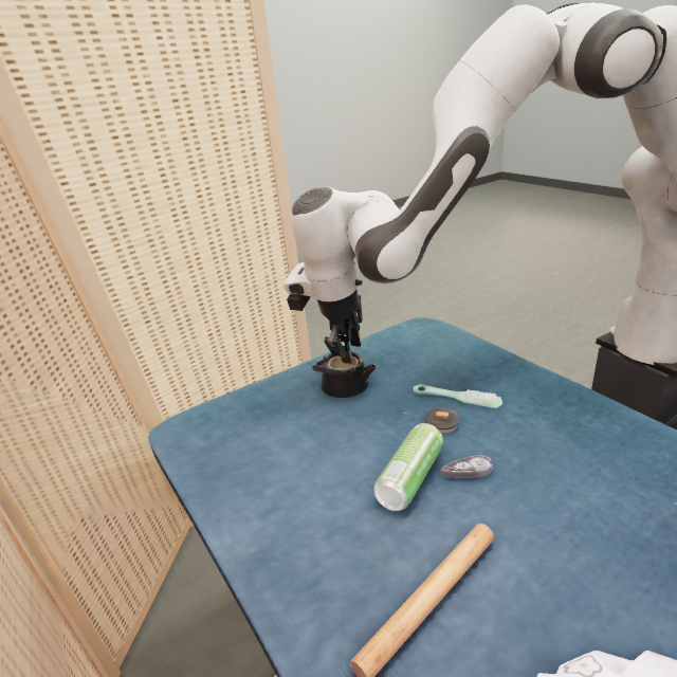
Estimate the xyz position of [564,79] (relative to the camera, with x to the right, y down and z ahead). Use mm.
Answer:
(320, -366, 719)

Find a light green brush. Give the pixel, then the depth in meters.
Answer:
[491,403], 0.919 meters

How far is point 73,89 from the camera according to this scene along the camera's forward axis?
1.054 meters

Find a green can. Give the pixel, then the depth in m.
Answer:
[413,449], 0.757 m

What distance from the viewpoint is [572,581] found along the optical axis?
0.610 m

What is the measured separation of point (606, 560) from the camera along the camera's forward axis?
2.068 feet

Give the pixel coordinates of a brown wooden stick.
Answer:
(414, 608)

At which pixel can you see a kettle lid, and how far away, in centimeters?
[445,419], 87.5 centimeters

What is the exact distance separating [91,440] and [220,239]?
2.039 ft

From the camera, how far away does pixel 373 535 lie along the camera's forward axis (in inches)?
27.27

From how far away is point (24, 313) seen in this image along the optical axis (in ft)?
3.319

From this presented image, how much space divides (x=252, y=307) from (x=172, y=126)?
0.562 m

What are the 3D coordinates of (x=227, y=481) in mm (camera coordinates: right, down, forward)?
(-176, 228, 808)

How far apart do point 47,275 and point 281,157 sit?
2.432 feet

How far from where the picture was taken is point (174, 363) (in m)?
1.434

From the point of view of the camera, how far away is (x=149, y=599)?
1400 mm

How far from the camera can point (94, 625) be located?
46.60 inches

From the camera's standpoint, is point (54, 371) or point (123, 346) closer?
point (54, 371)

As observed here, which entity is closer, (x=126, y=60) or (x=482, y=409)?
(x=482, y=409)

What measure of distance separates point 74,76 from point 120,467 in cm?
90.4

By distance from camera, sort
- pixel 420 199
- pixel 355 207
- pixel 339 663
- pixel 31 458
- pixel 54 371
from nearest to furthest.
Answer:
1. pixel 339 663
2. pixel 420 199
3. pixel 355 207
4. pixel 31 458
5. pixel 54 371

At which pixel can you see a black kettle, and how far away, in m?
[336, 377], 0.967 m
